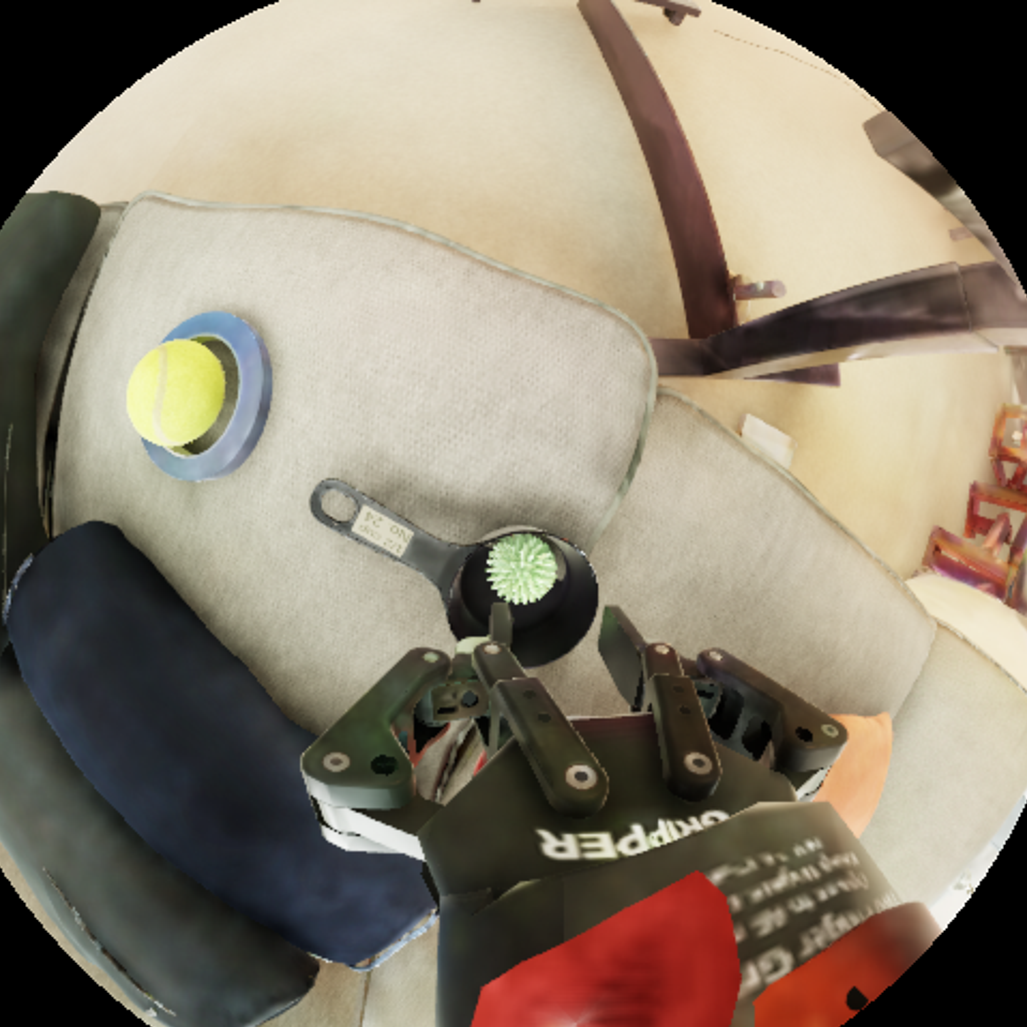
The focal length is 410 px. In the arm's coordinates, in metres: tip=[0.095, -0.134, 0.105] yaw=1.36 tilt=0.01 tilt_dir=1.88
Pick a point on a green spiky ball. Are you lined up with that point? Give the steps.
Green spiky ball: pixel (526, 560)
Where the gripper would land: (537, 581)
Gap right in the image ~ -0.006 m
Gap up in the image ~ 0.010 m
Image right, in the arm's axes = (cos(yaw), sin(yaw)) = (cos(1.36), sin(1.36)) = (0.209, 0.978)
Image up, in the arm's axes = (-sin(yaw), cos(yaw)) = (-0.978, 0.209)
Move = gap right * image right + gap up * image up = -0.006 * (0.209, 0.978) + 0.010 * (-0.978, 0.209) = (-0.011, -0.004) m
Goal = tip + move = (0.095, -0.134) + (-0.011, -0.004) = (0.084, -0.138) m
Distance to move = sqrt((-0.011)**2 + (-0.004)**2) = 0.012 m
Lined up (within 0.02 m)? 0.012 < 0.02, so yes
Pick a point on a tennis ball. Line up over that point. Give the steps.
Tennis ball: pixel (181, 389)
Where the gripper would land: (537, 581)
Gap right in the image ~ -0.194 m
Gap up in the image ~ 0.105 m
Image right, in the arm's axes = (cos(yaw), sin(yaw)) = (cos(1.36), sin(1.36)) = (0.209, 0.978)
Image up, in the arm's axes = (-sin(yaw), cos(yaw)) = (-0.978, 0.209)
Move = gap right * image right + gap up * image up = -0.194 * (0.209, 0.978) + 0.105 * (-0.978, 0.209) = (-0.143, -0.168) m
Goal = tip + move = (0.095, -0.134) + (-0.143, -0.168) = (-0.048, -0.302) m
Distance to move = sqrt((-0.143)**2 + (-0.168)**2) = 0.221 m
Lined up before moving (within 0.02 m)? 0.221 >= 0.02, so no
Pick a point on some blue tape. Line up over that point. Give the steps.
Blue tape: pixel (232, 335)
Where the gripper would land: (537, 581)
Gap right in the image ~ -0.183 m
Gap up in the image ~ 0.138 m
Image right, in the arm's axes = (cos(yaw), sin(yaw)) = (cos(1.36), sin(1.36)) = (0.209, 0.978)
Image up, in the arm's axes = (-sin(yaw), cos(yaw)) = (-0.978, 0.209)
Move = gap right * image right + gap up * image up = -0.183 * (0.209, 0.978) + 0.138 * (-0.978, 0.209) = (-0.173, -0.150) m
Goal = tip + move = (0.095, -0.134) + (-0.173, -0.150) = (-0.078, -0.284) m
Distance to move = sqrt((-0.173)**2 + (-0.150)**2) = 0.229 m
Lined up before moving (within 0.02 m)? 0.229 >= 0.02, so no
